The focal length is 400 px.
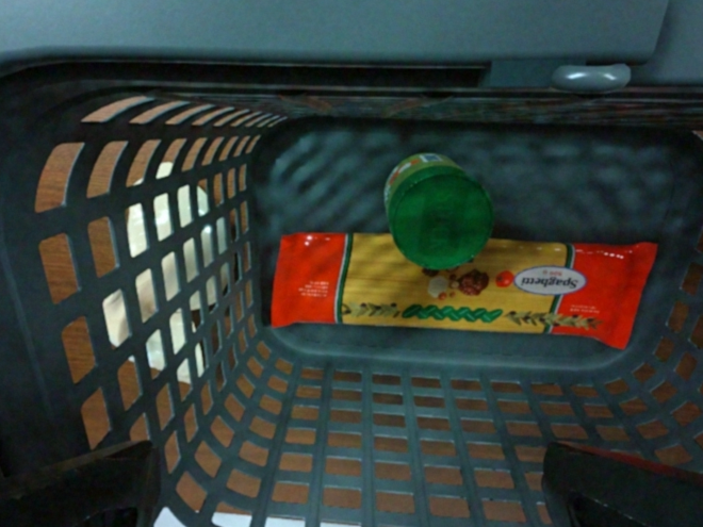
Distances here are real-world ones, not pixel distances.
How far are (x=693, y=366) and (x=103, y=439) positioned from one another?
526mm

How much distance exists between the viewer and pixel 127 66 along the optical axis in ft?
0.269

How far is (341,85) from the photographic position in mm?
84

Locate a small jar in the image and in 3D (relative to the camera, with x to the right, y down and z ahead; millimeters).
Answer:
(408, 163), at (42, -75, 300)

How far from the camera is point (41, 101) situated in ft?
0.308

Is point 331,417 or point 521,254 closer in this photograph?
point 521,254

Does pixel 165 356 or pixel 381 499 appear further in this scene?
pixel 381 499

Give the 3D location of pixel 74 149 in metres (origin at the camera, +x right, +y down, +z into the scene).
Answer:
(-0.254, -0.105, 0.354)

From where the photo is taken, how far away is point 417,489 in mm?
288

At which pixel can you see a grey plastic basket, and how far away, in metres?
[458, 79], 0.082 metres

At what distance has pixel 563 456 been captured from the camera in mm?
96

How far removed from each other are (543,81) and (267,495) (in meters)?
0.292

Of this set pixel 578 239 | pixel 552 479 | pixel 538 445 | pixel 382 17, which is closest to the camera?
pixel 382 17

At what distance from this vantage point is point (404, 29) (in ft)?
0.229

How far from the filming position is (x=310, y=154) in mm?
326

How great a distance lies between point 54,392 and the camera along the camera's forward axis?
14.3 centimetres

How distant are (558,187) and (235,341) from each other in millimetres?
291

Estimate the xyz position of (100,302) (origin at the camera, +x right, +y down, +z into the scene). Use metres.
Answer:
(-0.104, 0.016, 0.162)
